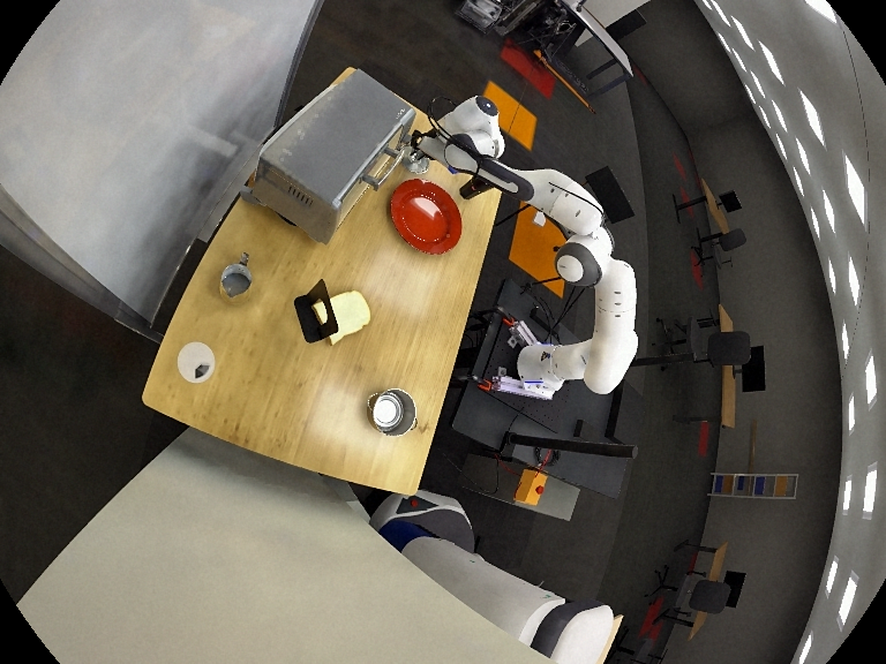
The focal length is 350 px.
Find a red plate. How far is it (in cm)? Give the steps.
Pixel: (423, 211)
Edges: (396, 187), (455, 246)
Span in pixels = √((455 − 396)² + (246 − 187)²) = 83 px
Actual span ≈ 25.8 cm
Distance from the camera = focal length × actual span / span in pixels = 350 × 25.8 / 83 = 108.8 cm
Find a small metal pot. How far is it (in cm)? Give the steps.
Pixel: (396, 406)
Edges: (389, 389), (393, 436)
Span in pixels = √((393 − 389)² + (436 − 389)²) = 47 px
Actual span ≈ 12.5 cm
Distance from the camera = focal length × actual span / span in pixels = 350 × 12.5 / 47 = 93.1 cm
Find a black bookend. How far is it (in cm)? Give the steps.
Pixel: (310, 333)
Edges: (309, 292), (323, 338)
Span in pixels = √((323 − 309)² + (338 − 292)²) = 48 px
Actual span ≈ 11.5 cm
Distance from the camera = focal length × actual span / span in pixels = 350 × 11.5 / 48 = 83.9 cm
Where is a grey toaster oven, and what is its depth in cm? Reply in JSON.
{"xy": [320, 152], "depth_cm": 61.6}
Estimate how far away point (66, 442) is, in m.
0.824
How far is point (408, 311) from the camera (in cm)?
97.2
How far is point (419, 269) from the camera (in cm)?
101.0
